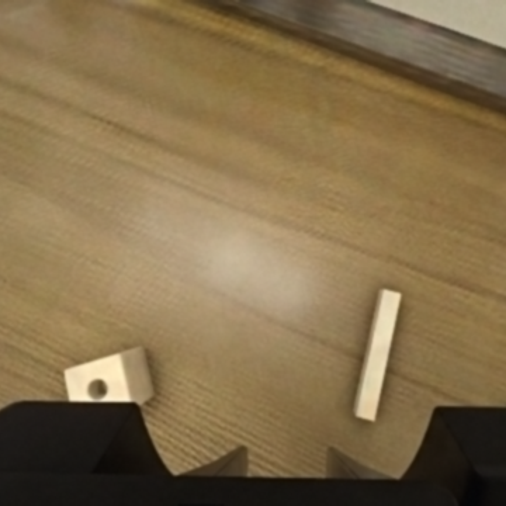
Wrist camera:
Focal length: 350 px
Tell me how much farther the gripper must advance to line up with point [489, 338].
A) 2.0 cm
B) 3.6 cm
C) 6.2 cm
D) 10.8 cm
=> C
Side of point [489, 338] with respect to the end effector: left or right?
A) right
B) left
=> A
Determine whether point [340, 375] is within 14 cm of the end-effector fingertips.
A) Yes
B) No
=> A
